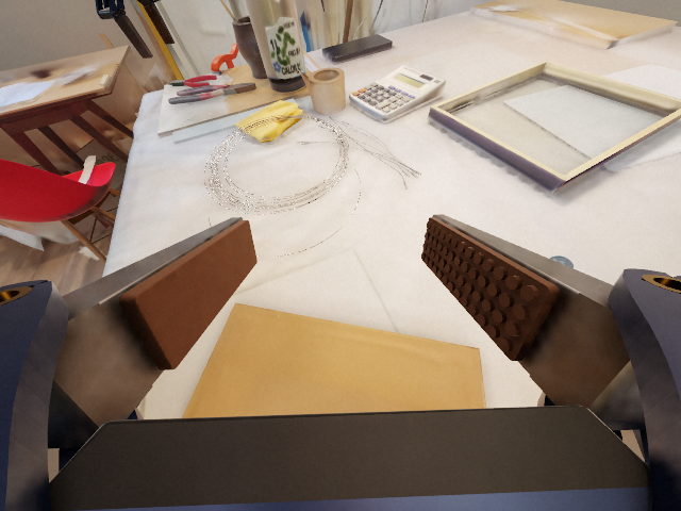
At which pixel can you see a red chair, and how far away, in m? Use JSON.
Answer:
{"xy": [37, 187], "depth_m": 0.868}

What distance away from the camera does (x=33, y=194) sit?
87.8 centimetres

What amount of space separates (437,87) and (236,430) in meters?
0.499

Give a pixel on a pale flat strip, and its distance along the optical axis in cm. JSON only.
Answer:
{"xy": [228, 124], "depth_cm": 37.9}

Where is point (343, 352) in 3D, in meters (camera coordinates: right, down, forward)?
(0.002, 0.079, 0.163)

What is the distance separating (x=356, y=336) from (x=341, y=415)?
160mm

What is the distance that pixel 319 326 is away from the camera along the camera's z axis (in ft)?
0.573

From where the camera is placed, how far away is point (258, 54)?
1.374 ft

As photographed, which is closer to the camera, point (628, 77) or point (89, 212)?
point (628, 77)

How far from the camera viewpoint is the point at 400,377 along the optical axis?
0.151 meters

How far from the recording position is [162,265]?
0.149 feet

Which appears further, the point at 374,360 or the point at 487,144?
the point at 487,144

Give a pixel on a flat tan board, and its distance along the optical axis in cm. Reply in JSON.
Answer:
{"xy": [618, 23], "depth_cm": 44.9}

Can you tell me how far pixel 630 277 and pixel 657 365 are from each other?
0.020 metres

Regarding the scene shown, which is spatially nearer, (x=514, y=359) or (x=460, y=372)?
(x=514, y=359)

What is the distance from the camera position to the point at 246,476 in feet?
0.048

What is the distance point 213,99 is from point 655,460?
618mm

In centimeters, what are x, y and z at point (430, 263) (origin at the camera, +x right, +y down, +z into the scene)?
(3.7, 0.3, 8.2)

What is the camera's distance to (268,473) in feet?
0.049

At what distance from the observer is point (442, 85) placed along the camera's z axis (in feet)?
1.183

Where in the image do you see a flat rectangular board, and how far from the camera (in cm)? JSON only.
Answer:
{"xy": [268, 96], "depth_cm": 41.6}
